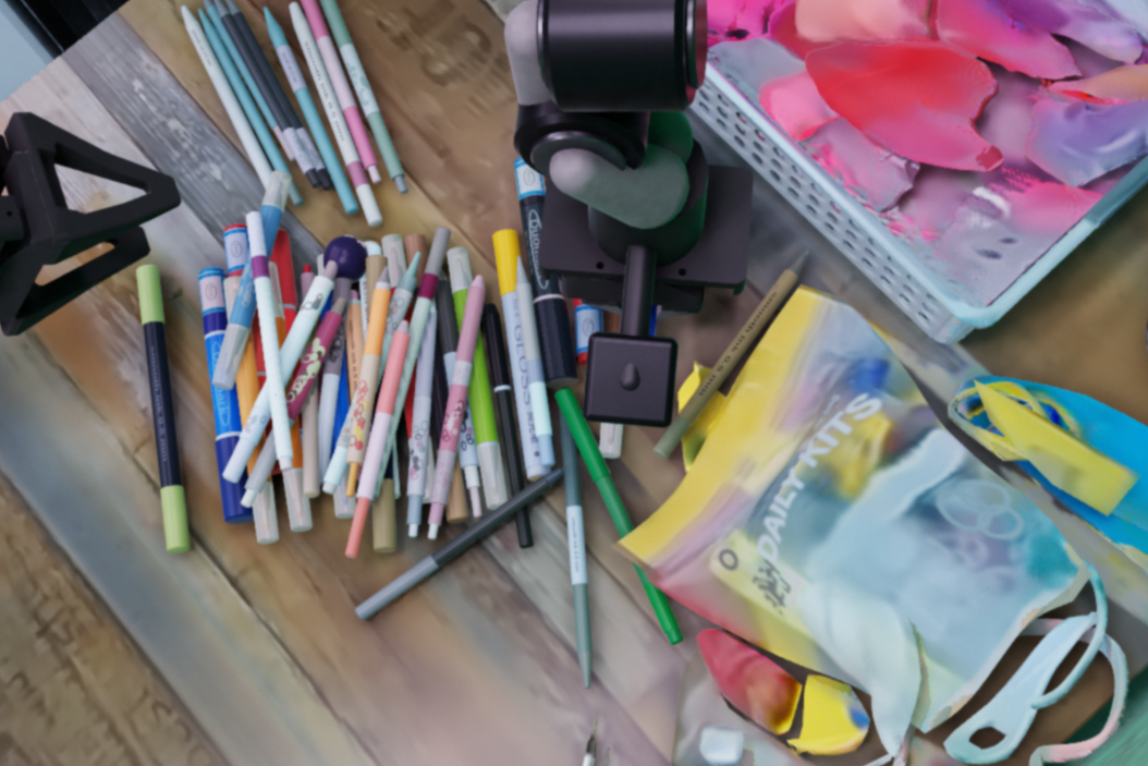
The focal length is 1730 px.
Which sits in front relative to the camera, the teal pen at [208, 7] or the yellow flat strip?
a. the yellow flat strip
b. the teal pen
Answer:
a
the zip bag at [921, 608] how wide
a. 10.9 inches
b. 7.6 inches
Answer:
b
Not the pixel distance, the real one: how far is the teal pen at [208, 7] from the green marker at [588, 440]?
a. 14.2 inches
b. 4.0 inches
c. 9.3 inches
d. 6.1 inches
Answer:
a
